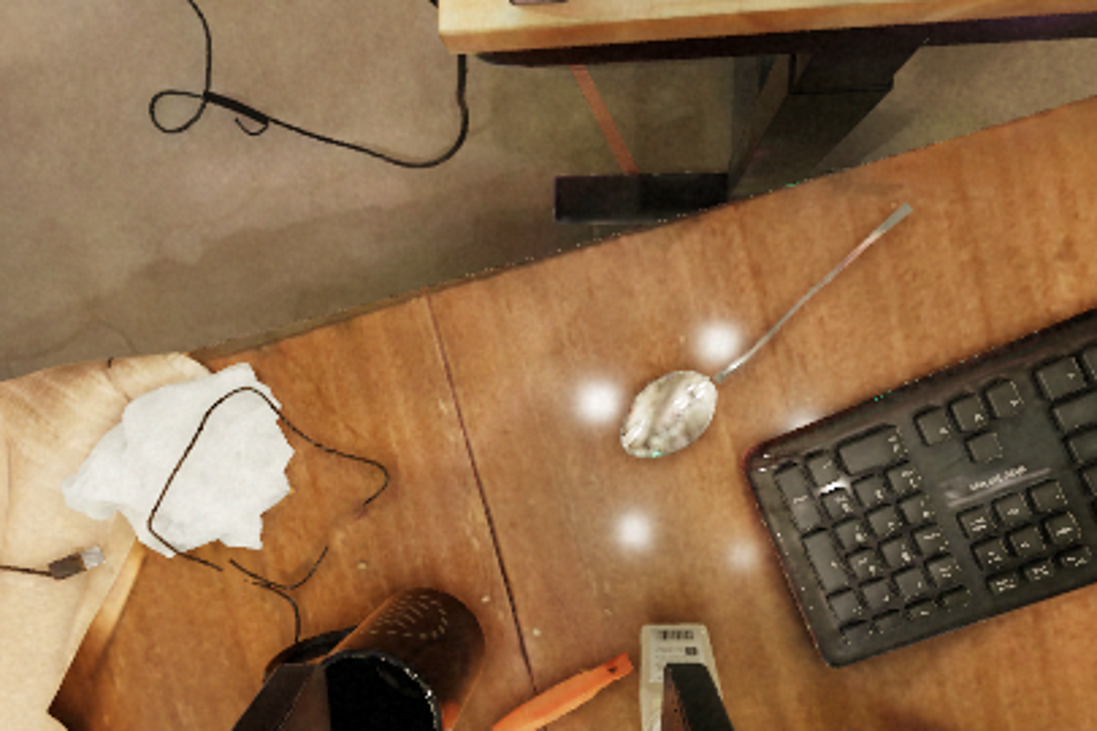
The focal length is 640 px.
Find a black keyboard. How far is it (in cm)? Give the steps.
Position in the image: (941, 496)
Endpoints: (990, 349), (1087, 587)
Size in pixels = √((1087 − 990)² + (587 − 349)²) = 257 px
True size ≈ 14.2 cm
Distance from the camera = focal length × true size ÷ size in pixels = 640 × 14.2 ÷ 257 = 35.4 cm
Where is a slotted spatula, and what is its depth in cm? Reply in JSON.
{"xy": [537, 707], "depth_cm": 41.2}
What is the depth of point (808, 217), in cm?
37.5
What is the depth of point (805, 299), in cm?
37.4
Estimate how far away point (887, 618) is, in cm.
36.7
